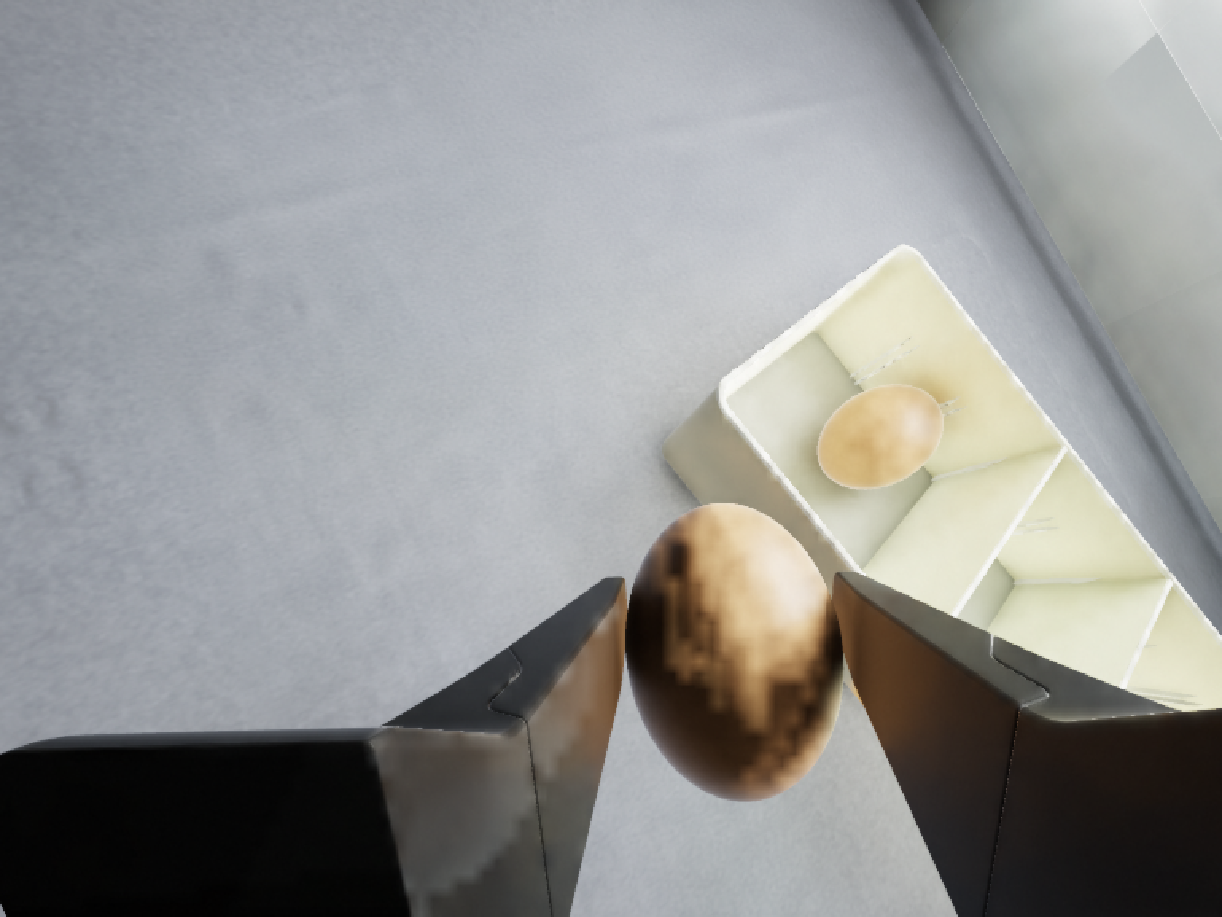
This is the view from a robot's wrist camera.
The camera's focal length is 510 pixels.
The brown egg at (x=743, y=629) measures 40 millimeters across.
